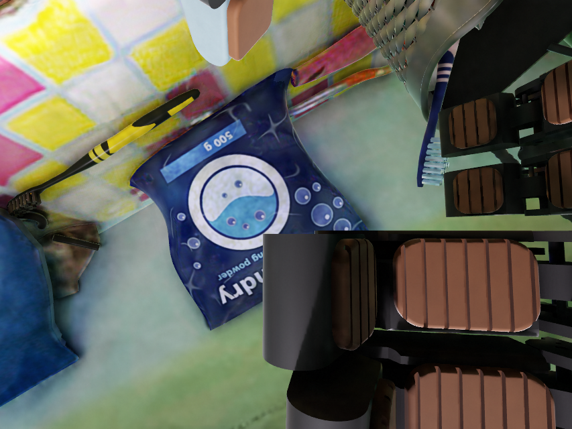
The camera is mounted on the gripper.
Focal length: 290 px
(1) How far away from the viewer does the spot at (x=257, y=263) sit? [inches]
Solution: 10.2
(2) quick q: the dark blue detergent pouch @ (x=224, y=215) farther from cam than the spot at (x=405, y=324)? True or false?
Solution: true
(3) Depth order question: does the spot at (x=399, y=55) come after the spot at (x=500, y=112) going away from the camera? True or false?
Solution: true
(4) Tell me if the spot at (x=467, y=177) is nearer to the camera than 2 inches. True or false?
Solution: false
